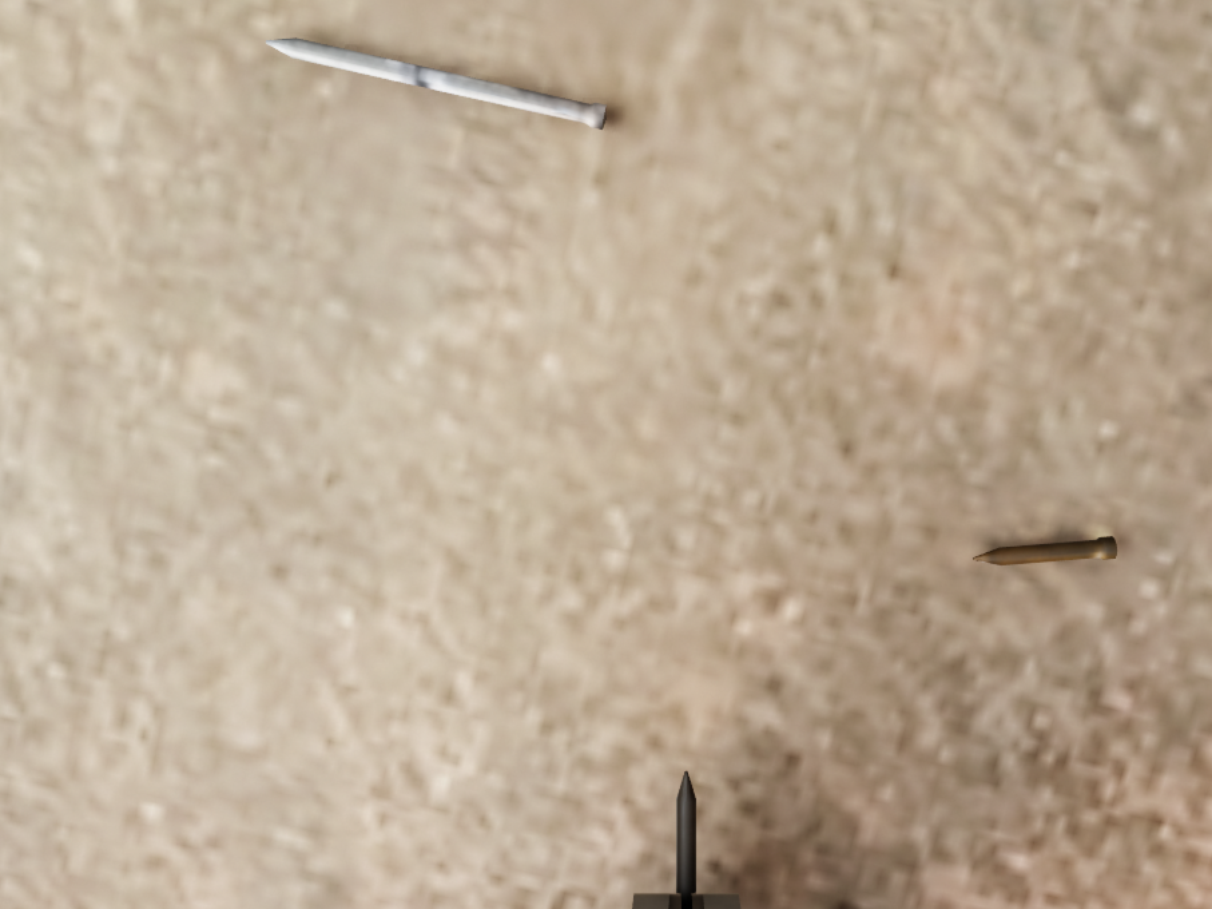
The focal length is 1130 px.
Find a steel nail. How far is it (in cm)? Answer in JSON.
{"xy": [293, 47], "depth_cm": 15.7}
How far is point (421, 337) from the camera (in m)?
0.166
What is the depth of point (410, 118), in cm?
16.2
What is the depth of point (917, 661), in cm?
17.3
